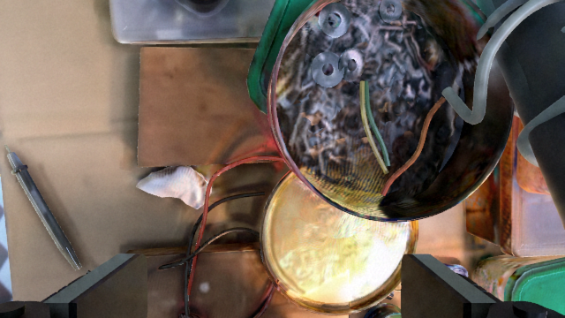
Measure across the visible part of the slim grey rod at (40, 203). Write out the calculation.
True size ~ 12.3 cm
Edges: (4, 144), (80, 268)
Apparent size = sqrt((80 - 4)**2 + (268 - 144)**2) = 145 px
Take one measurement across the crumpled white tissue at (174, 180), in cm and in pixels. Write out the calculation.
True size ~ 2.7 cm
Edges: (169, 196), (179, 166)
Apparent size = sqrt((179 - 169)**2 + (196 - 166)**2) = 32 px
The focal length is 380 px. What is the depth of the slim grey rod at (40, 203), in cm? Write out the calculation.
Depth = focal length * true size / apparent size = 380 * 12.3 / 145 = 32.2 cm
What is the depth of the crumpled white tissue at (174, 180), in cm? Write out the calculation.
Depth = focal length * true size / apparent size = 380 * 2.7 / 32 = 32.1 cm
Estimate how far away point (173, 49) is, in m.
0.317
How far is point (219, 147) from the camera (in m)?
0.325
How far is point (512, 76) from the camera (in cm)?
19.3
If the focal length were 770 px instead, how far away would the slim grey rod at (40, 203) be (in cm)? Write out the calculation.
Depth = focal length * true size / apparent size = 770 * 12.3 / 145 = 65.3 cm
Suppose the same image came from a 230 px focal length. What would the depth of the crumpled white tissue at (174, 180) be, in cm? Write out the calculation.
Depth = focal length * true size / apparent size = 230 * 2.7 / 32 = 19.4 cm
